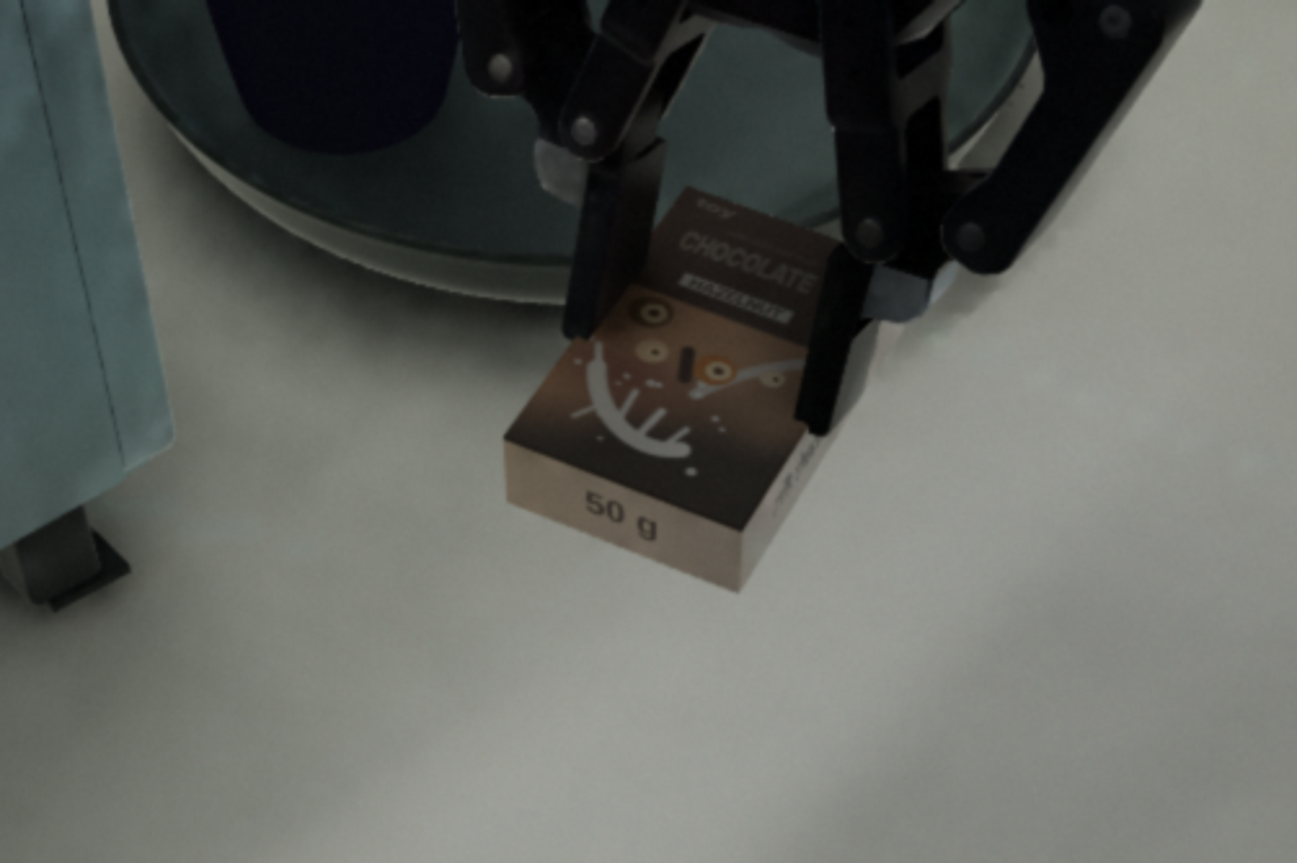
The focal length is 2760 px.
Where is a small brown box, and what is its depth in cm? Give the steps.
Pixel: (626, 412)
Endpoints: (600, 325), (819, 462)
Size in the image = √((819 − 600)² + (462 − 325)²) = 258 px
Actual size ≈ 4.9 cm
Distance from the camera = focal length × actual size ÷ size in the image = 2760 × 4.9 ÷ 258 = 52.4 cm
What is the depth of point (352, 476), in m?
0.656
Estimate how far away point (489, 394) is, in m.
0.676
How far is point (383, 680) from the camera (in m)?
0.615
